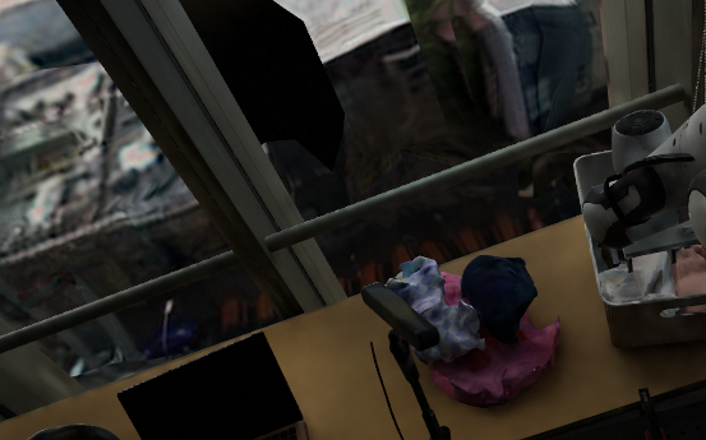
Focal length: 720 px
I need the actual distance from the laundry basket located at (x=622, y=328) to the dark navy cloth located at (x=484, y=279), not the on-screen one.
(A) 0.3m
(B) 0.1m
A

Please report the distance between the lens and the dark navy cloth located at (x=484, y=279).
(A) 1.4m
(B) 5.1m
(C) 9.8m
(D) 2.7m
A

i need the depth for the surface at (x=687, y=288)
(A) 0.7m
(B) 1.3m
B

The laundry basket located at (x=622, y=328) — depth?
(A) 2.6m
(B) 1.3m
B

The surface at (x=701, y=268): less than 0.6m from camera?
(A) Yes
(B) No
B

